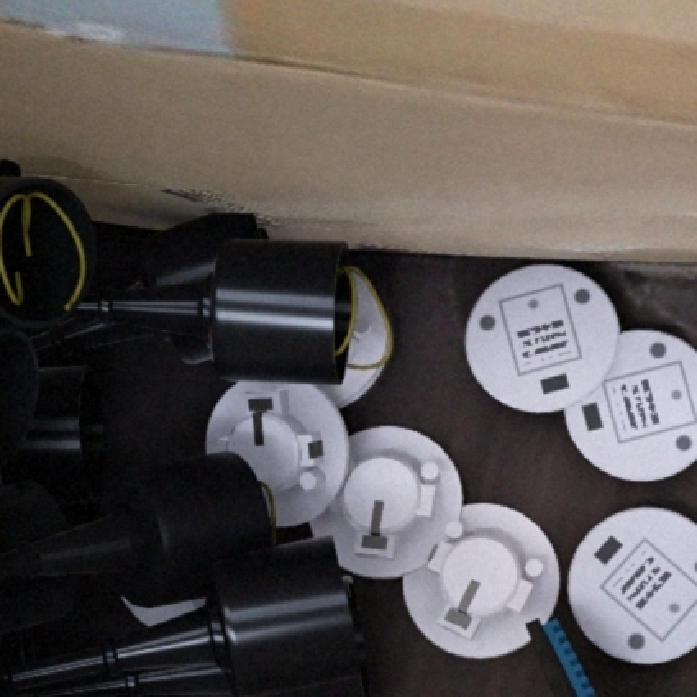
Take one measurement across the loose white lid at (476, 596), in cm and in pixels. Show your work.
Real size ≈ 3.9 cm
Edges: (436, 645), (536, 526)
Apparent size = √((536 - 436)² + (645 - 526)²) = 155 px
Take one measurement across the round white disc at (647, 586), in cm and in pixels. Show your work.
Real size ≈ 3.8 cm
Edges: (647, 508), (647, 662)
Apparent size = 662 - 508 = 154 px
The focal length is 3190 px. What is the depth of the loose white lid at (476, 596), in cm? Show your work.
Distance from the camera = focal length × real size / apparent size = 3190 × 3.9 / 155 = 80.3 cm
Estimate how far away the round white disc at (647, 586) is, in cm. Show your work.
Distance from the camera = focal length × real size / apparent size = 3190 × 3.8 / 154 = 78.7 cm
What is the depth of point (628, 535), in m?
0.79
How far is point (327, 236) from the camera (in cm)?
79.7
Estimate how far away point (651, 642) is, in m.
0.78
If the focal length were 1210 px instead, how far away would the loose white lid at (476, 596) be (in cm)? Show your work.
Distance from the camera = focal length × real size / apparent size = 1210 × 3.9 / 155 = 30.4 cm
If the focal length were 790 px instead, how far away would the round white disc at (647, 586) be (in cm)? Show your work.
Distance from the camera = focal length × real size / apparent size = 790 × 3.8 / 154 = 19.5 cm
